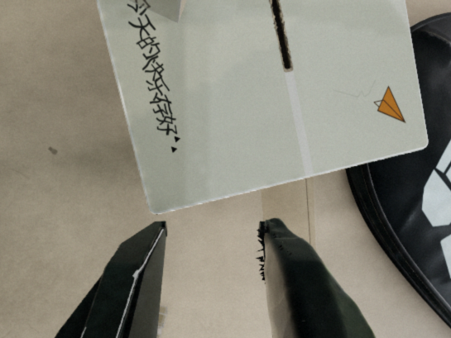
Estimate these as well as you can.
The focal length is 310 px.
At what distance from the camera does point (242, 52) appear, in centimetres? 11.7
Point (106, 73), left or right of the fingertips, and how much, in centimetres? 8.4 left
Relative to my fingertips, how far to the side is point (242, 52), in centimetres? 1.2 right
